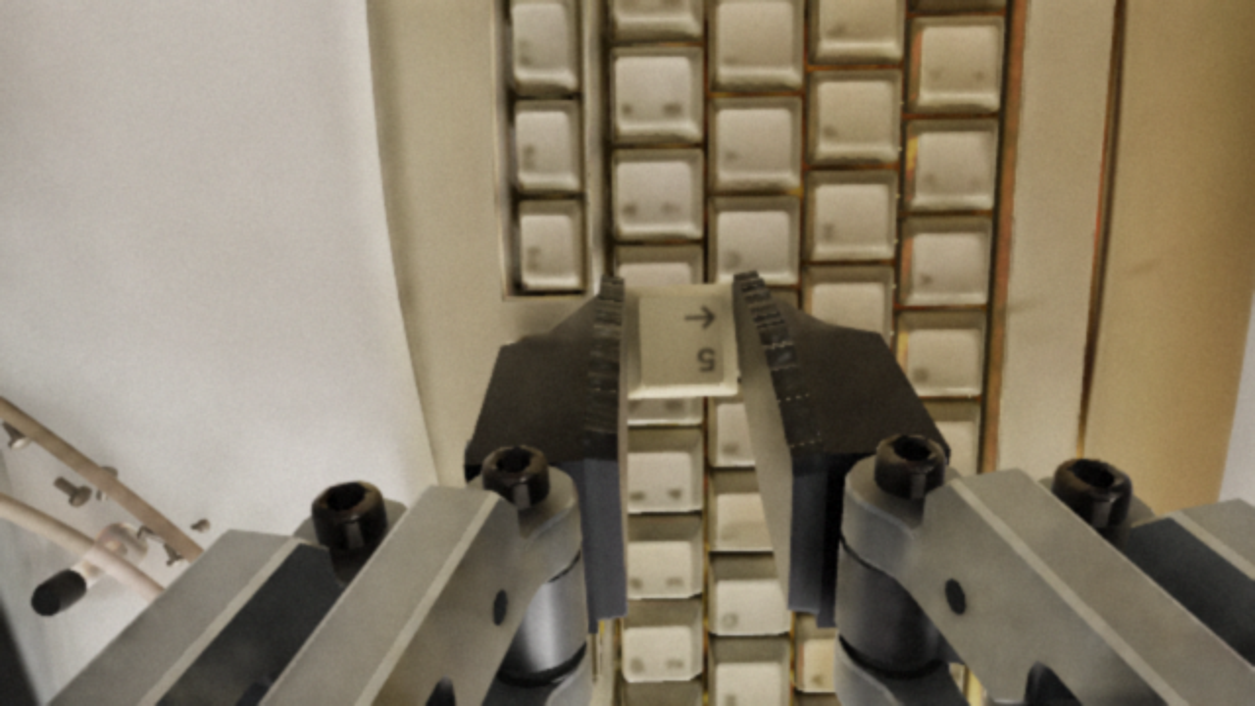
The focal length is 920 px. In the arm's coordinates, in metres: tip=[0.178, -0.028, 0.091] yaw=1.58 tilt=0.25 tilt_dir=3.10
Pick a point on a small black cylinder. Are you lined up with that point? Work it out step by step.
Small black cylinder: pixel (53, 593)
Spot straight below the gripper: (667, 280)
Gap right in the picture ~ -0.127 m
Gap up in the picture ~ -0.059 m
Picture right, in the arm's axes = (cos(yaw), sin(yaw)) = (cos(1.58), sin(1.58)) = (-0.009, 1.000)
Picture up, in the arm's axes = (-sin(yaw), cos(yaw)) = (-1.000, -0.009)
Move = gap right * picture right + gap up * picture up = -0.127 * (-0.009, 1.000) + (-0.059) * (-1.000, -0.009) = (0.060, -0.126) m
New position = tip + move = (0.178, -0.028) + (0.060, -0.126) = (0.238, -0.154) m
Distance to move = sqrt(0.060**2 + (-0.126)**2) = 0.140 m
Lined up (within 0.02 m)? 0.140 >= 0.02, so no
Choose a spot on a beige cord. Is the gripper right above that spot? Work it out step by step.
Beige cord: pixel (177, 544)
Spot straight below the gripper: (667, 280)
Gap right in the picture ~ -0.105 m
Gap up in the picture ~ -0.053 m
Picture right, in the arm's axes = (cos(yaw), sin(yaw)) = (cos(1.58), sin(1.58)) = (-0.009, 1.000)
Picture up, in the arm's axes = (-sin(yaw), cos(yaw)) = (-1.000, -0.009)
Move = gap right * picture right + gap up * picture up = -0.105 * (-0.009, 1.000) + (-0.053) * (-1.000, -0.009) = (0.054, -0.105) m
New position = tip + move = (0.178, -0.028) + (0.054, -0.105) = (0.232, -0.133) m
Distance to move = sqrt(0.054**2 + (-0.105)**2) = 0.118 m
Lined up (within 0.02 m)? 0.118 >= 0.02, so no
